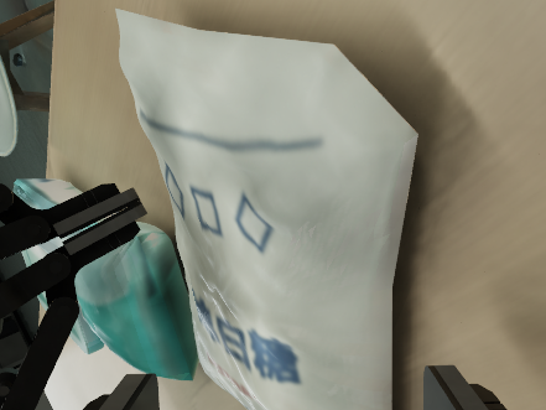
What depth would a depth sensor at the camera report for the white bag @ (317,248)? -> roughly 16.9 centimetres
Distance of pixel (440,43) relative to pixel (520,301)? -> roughly 7.0 centimetres
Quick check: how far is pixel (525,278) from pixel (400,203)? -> roughly 3.7 centimetres
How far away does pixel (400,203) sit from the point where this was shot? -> roughly 15.1 centimetres
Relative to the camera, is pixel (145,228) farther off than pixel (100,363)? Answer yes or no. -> no
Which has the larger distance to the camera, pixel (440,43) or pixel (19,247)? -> pixel (19,247)
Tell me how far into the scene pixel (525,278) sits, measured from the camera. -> roughly 14.6 centimetres
